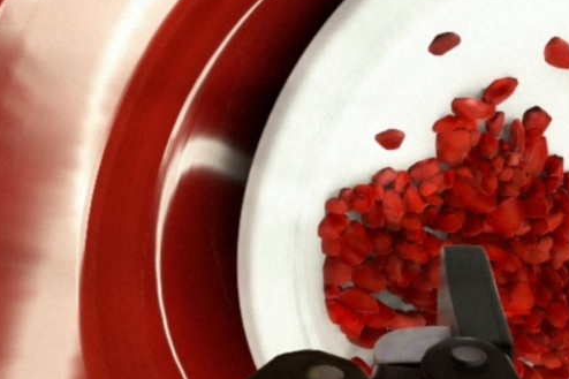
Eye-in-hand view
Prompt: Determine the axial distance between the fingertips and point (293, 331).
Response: 32 mm

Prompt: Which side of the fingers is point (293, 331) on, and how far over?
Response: left by 45 mm

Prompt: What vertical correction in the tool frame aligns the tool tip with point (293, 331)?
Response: down by 23 mm

